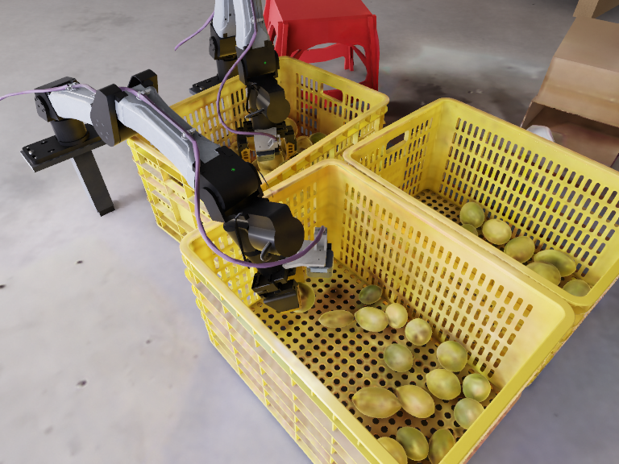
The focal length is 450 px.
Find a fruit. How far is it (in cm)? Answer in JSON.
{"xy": [400, 355], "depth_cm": 79.8}
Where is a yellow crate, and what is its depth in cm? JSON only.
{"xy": [431, 155], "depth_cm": 111.3}
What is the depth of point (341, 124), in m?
1.16
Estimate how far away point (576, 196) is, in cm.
89.7
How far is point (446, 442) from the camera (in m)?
0.70
